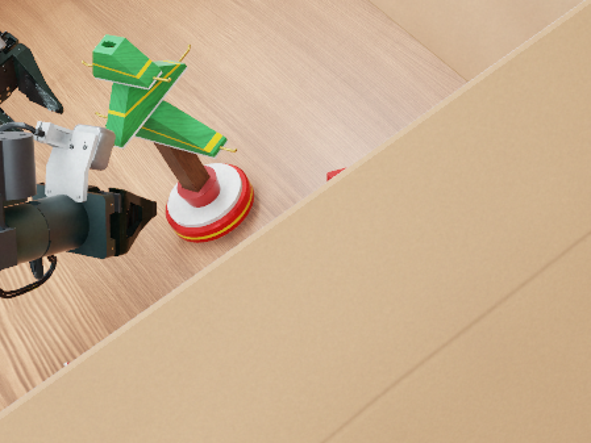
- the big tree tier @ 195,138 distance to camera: 179 centimetres
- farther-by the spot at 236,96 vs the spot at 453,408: 115 centimetres
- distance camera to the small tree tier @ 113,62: 174 centimetres
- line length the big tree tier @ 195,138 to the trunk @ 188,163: 8 centimetres
